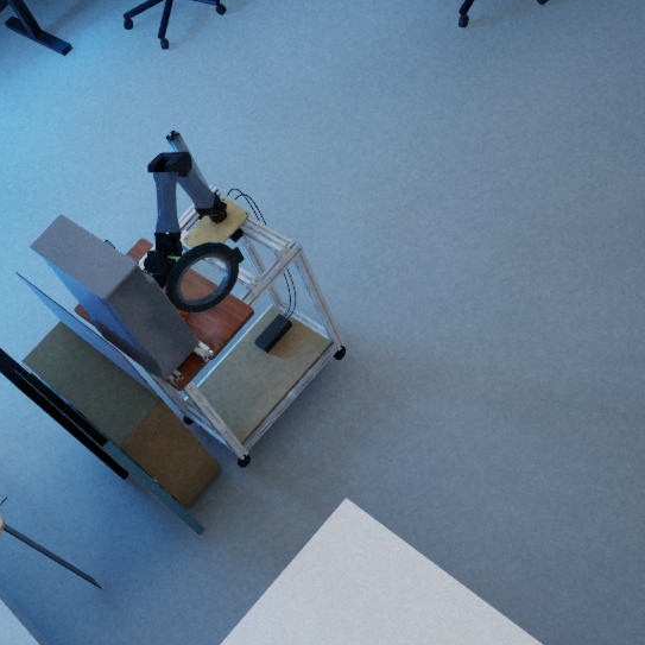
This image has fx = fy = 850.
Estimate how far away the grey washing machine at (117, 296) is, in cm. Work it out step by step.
Actual size ≈ 57.7 cm
Opposite edges: (47, 226), (182, 362)
Size in the image = √((182 - 47)² + (362 - 226)²) = 192 px
Depth = focal length · actual size / size in the image = 850 · 57.7 / 192 = 255.4 cm
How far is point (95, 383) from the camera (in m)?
3.09
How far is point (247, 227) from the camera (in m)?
2.95
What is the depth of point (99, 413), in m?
3.02
